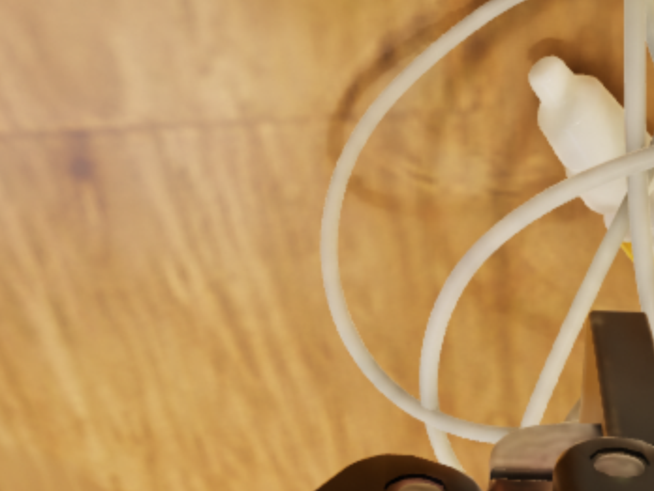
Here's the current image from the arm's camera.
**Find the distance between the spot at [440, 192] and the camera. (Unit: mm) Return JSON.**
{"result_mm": 332}

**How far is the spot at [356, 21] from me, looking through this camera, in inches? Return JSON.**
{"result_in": 11.8}

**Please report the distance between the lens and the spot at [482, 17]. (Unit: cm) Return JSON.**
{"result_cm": 28.9}

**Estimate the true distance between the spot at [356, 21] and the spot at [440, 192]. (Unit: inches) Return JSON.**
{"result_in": 2.0}

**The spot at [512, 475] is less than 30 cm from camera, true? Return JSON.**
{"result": true}

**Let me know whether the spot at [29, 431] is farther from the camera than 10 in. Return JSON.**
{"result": true}

